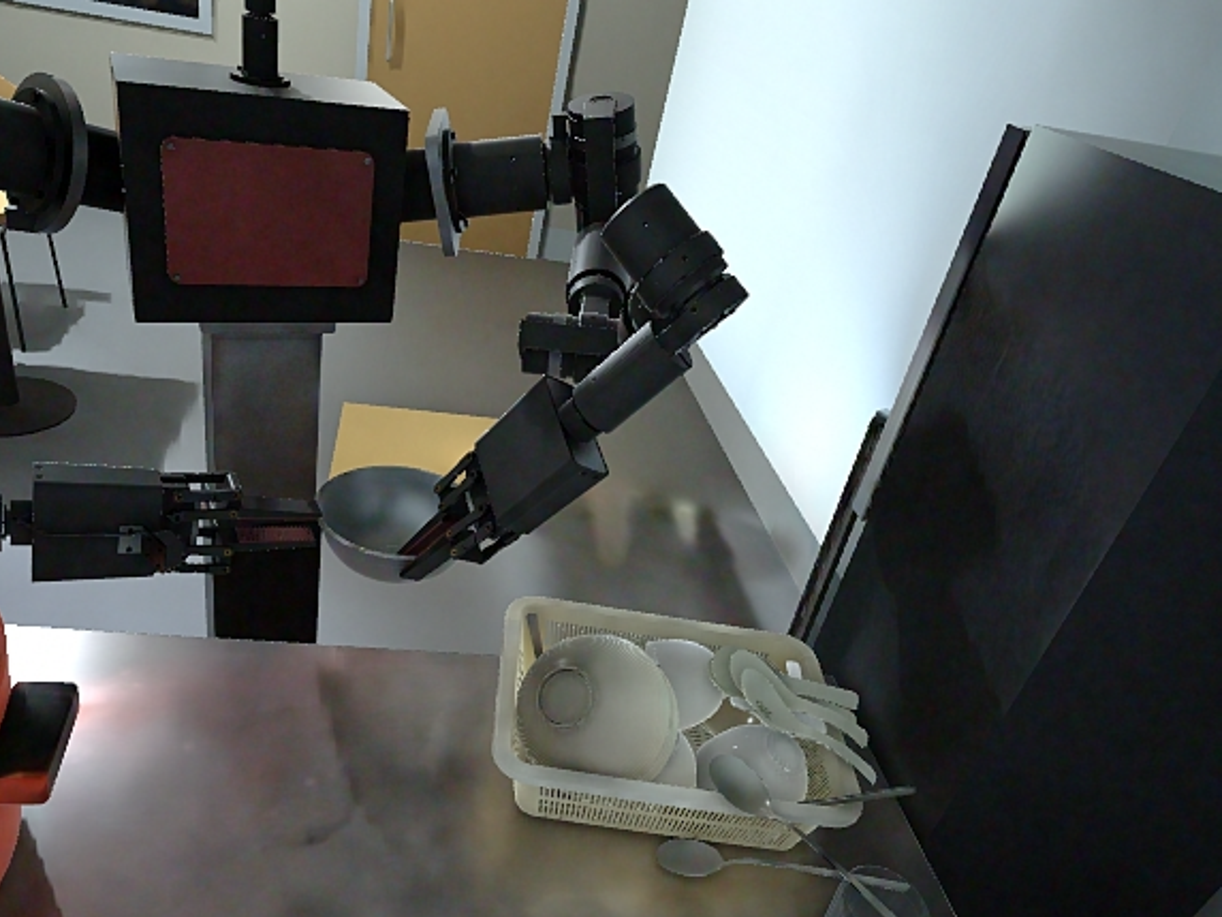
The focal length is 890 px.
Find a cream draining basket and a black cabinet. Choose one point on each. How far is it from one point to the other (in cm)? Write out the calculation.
Cream draining basket: pixel (507, 702), depth: about 93.5 cm
Black cabinet: pixel (994, 199), depth: about 96.8 cm
Difference in the image plane: about 75.1 cm
Depth difference = 96.8 - 93.5 = 3.3 cm
Total distance = sqrt(difference in the image plane^2 + depth difference^2) = sqrt(75.1^2 + 3.3^2) = 75.2 cm
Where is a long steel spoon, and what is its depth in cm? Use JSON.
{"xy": [688, 858], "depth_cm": 92.6}
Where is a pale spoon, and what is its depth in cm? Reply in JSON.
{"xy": [780, 721], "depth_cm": 97.4}
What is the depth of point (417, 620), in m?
2.353
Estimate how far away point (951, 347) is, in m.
1.024
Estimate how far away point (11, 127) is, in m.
0.917
